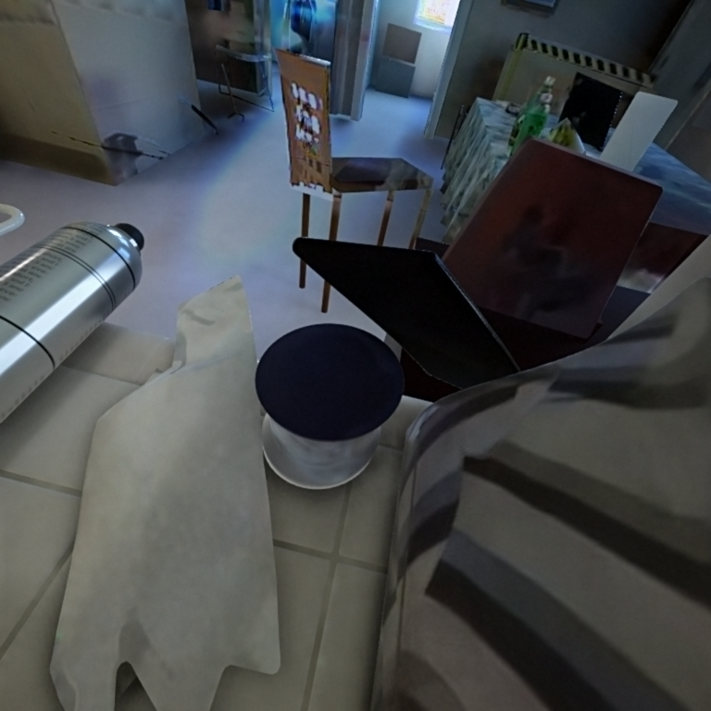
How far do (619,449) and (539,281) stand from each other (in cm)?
57.1

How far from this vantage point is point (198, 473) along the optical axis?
14.8 cm

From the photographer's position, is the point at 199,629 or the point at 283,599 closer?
the point at 199,629

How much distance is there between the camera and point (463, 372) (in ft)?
0.675

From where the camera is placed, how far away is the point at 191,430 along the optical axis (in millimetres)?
162

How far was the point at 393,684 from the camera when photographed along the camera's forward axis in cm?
11.5

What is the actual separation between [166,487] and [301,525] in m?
0.064

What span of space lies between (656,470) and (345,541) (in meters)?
0.128

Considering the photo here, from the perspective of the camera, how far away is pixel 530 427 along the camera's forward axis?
12.7cm

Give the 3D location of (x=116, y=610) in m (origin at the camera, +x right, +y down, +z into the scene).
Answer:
(-0.079, 0.084, 0.114)

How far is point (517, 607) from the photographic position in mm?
97

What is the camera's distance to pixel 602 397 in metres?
0.114

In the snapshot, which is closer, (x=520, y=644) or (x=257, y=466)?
(x=520, y=644)

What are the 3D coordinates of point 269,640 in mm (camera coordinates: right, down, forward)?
(-27, 90, 109)

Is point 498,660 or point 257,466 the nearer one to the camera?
point 498,660

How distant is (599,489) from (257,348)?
1416mm

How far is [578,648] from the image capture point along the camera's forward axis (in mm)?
83
